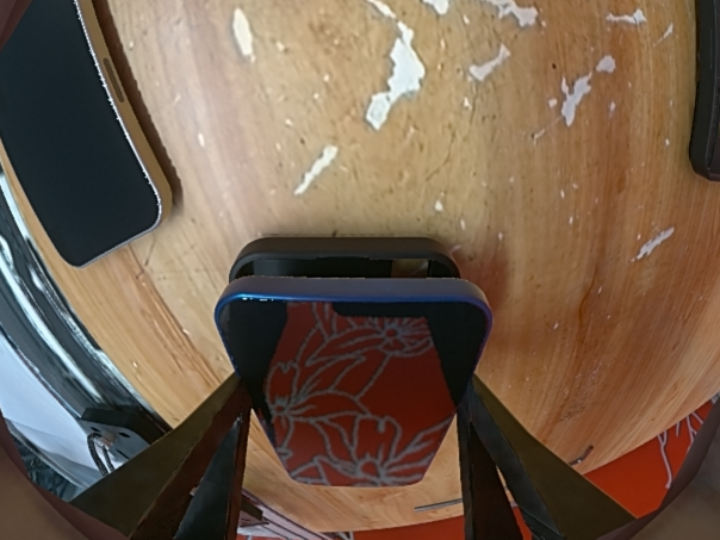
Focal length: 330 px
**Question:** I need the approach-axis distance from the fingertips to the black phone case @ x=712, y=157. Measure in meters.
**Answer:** 0.035m.

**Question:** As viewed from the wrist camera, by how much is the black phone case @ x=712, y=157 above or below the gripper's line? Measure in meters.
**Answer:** 0.082m up.

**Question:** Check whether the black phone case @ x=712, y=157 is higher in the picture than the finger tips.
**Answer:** Yes.

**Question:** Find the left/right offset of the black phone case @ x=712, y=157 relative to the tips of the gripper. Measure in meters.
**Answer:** 0.170m right.

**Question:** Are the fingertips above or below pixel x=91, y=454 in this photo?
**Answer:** Above.

